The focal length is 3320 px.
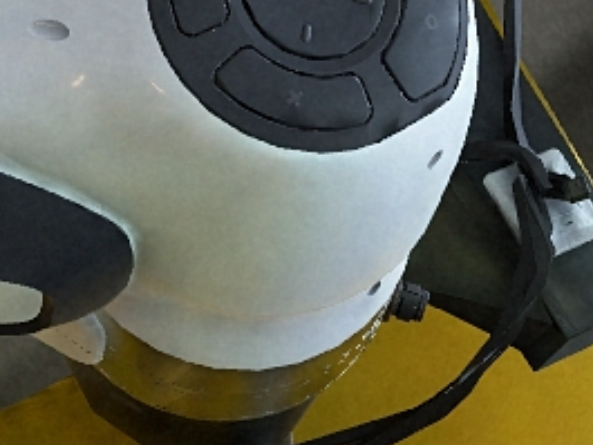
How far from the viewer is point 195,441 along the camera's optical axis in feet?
2.857

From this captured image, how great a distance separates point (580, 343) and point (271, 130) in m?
0.208

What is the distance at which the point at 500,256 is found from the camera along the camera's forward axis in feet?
2.789

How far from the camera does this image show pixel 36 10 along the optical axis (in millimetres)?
688

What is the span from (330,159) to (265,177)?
0.046ft

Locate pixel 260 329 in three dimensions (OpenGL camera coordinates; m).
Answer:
(-0.008, -0.025, -0.771)

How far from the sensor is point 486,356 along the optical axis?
84.4 centimetres

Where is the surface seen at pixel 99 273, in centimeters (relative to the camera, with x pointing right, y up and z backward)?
(-4.3, -1.1, -72.4)

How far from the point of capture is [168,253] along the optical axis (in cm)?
72.5

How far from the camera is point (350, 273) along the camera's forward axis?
0.732m

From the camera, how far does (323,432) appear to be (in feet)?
3.145

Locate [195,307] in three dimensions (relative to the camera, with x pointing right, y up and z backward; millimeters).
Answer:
(-23, -19, -760)

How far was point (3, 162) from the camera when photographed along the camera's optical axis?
0.703 metres

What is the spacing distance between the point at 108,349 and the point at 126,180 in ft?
0.395

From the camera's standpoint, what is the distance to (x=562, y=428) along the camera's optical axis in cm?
97.9
